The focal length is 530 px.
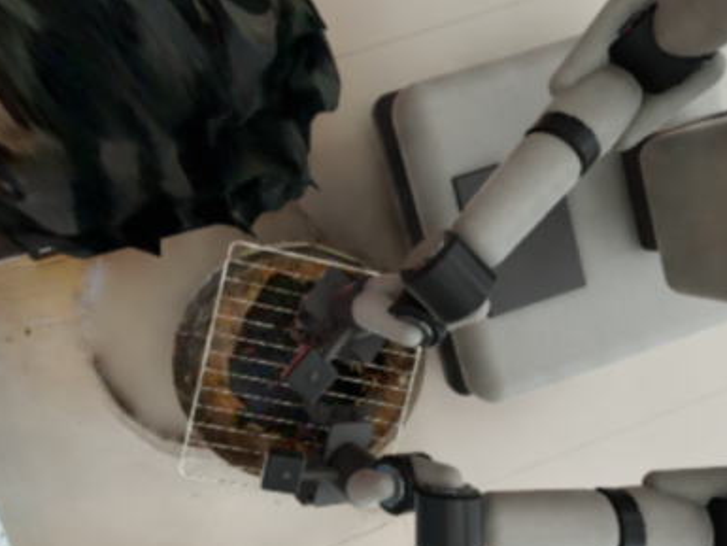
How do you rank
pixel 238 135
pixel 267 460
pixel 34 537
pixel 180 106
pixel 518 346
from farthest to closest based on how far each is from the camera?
pixel 34 537
pixel 518 346
pixel 267 460
pixel 238 135
pixel 180 106

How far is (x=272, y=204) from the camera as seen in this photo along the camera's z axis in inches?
11.16

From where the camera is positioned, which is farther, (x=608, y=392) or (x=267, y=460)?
(x=608, y=392)

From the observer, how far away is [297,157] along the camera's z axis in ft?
0.898

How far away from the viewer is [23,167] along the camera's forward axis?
21.6cm

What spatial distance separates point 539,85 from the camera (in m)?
0.724

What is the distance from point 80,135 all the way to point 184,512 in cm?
83.3

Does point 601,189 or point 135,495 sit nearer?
point 601,189

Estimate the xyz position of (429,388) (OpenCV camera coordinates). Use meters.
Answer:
(0.115, 0.206, 0.952)

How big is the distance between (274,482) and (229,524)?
0.428 m

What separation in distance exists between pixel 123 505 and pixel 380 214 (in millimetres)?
657

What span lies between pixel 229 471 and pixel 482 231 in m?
0.669

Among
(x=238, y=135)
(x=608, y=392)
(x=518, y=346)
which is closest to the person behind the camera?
(x=238, y=135)

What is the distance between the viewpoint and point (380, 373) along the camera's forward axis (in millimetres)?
882

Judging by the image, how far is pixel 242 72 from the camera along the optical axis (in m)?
0.238

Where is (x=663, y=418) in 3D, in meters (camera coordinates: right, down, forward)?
(0.571, 0.279, 1.057)

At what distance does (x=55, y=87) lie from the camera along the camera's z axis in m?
0.219

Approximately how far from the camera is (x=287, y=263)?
0.824 metres

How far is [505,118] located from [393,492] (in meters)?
0.491

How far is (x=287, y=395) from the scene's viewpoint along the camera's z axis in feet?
2.772

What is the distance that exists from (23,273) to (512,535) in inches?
30.47

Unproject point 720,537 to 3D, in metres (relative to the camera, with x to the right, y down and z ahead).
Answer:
(0.320, 0.239, 0.501)

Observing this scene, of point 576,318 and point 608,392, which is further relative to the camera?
point 608,392
